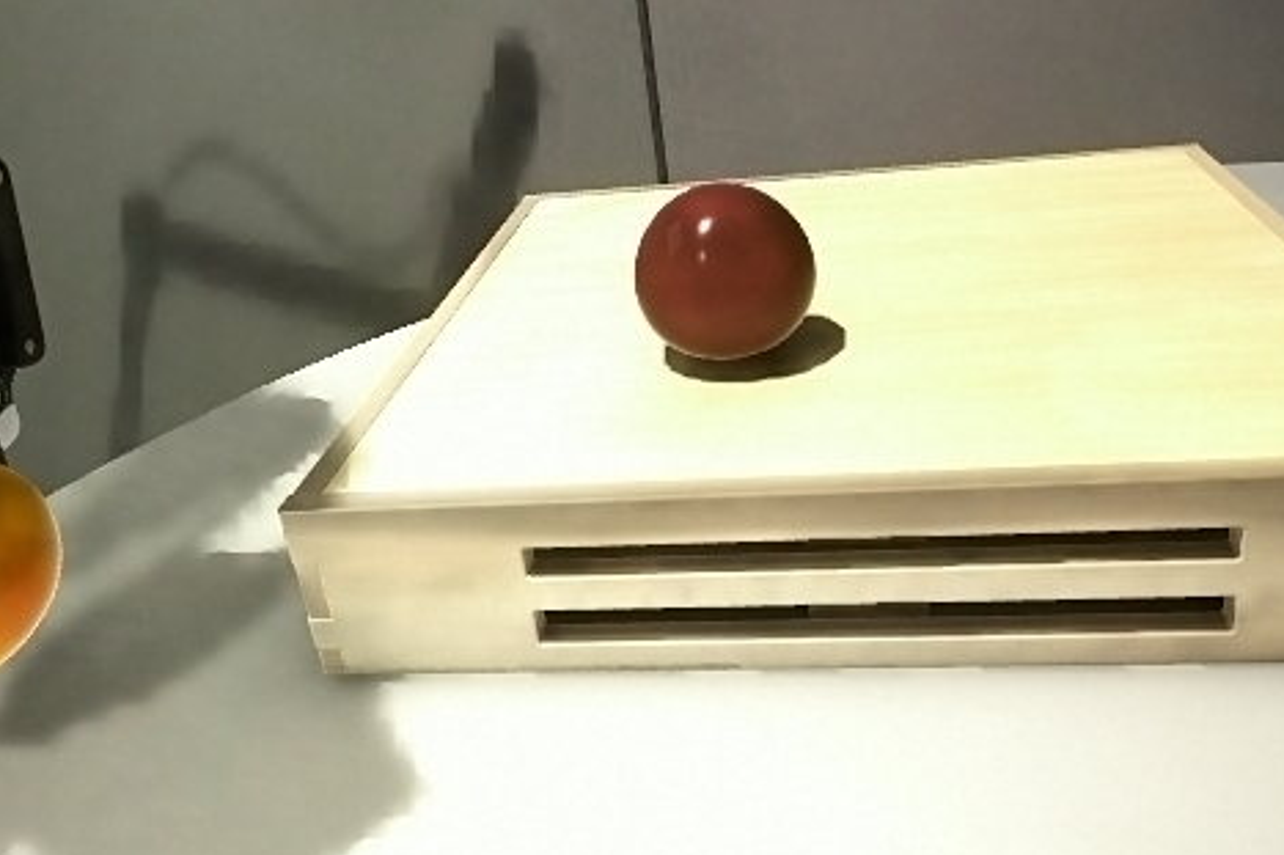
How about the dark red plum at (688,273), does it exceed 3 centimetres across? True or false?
True
